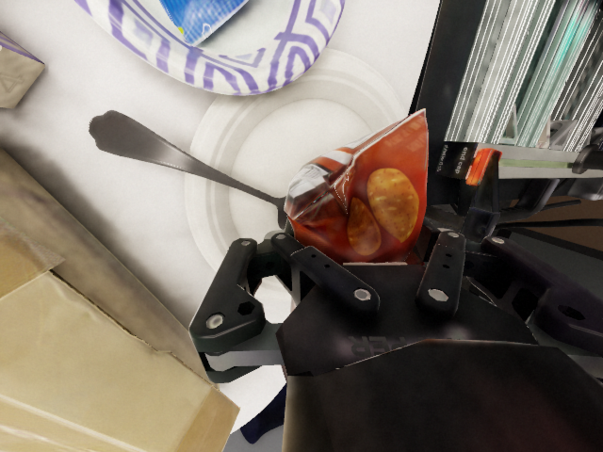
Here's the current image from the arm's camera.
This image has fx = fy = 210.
Operator: What depth would a depth sensor at the camera report for the spot at pixel (391, 333), in inches?
Robot: 2.6
Operator: The silver cake server at (115, 129) is how far from the camera, in inches?
Robot: 4.2
Operator: Check whether the distance from the camera to the spot at pixel (76, 265) exceeds 8 inches. Reply YES or NO.
Robot: NO.
Operator: How far away does the cord at (588, 221) sit from the point where this was shot, in inches?
Robot: 12.3
